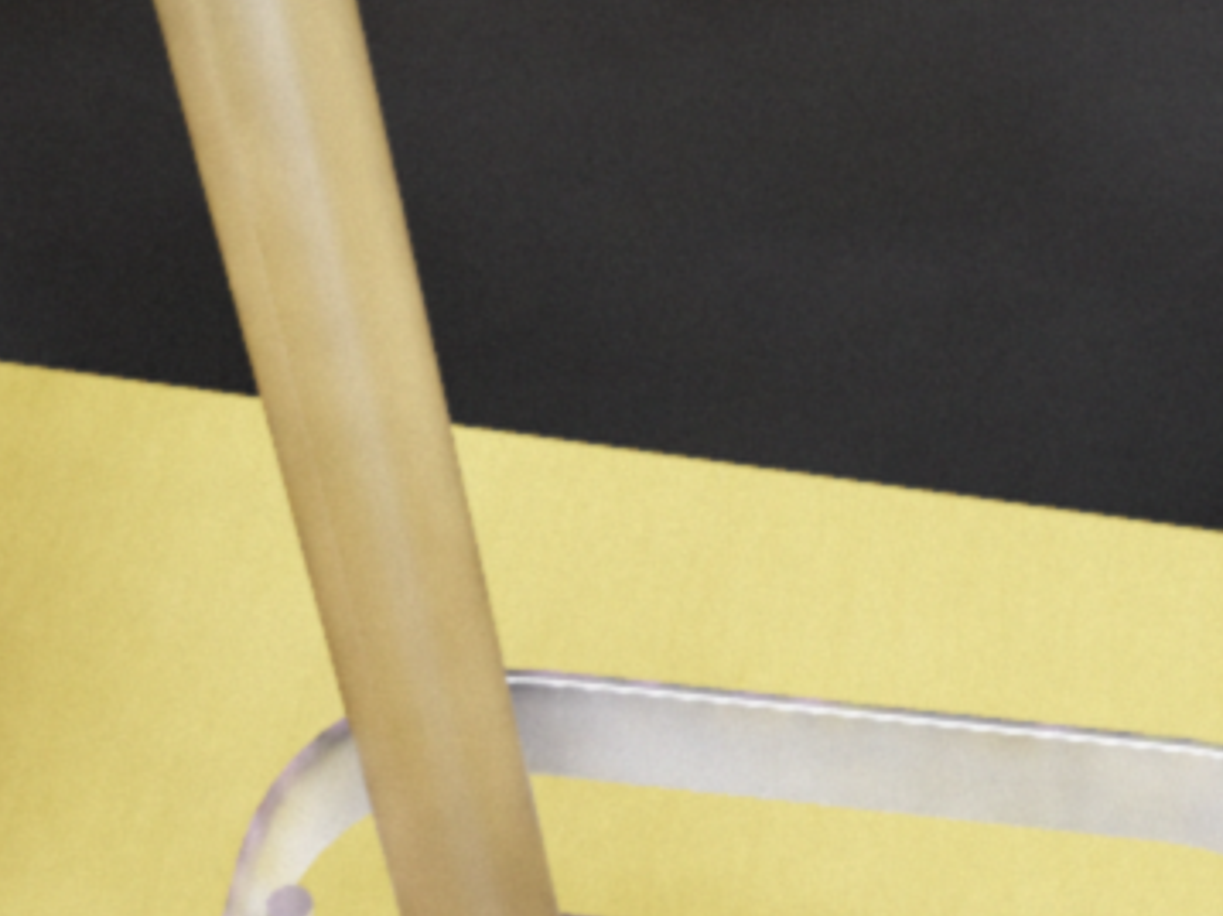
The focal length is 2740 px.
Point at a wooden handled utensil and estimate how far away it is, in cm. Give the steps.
Location: (445, 791)
Edge pixels: (349, 727), (508, 687)
Size in the image = √((508 - 349)² + (727 - 687)²) = 164 px
Real size ≈ 1.0 cm
Depth = focal length × real size / size in the image = 2740 × 1.0 / 164 = 16.7 cm
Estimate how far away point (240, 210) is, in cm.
16.5
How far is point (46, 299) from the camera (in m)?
0.546
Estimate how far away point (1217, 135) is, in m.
0.500
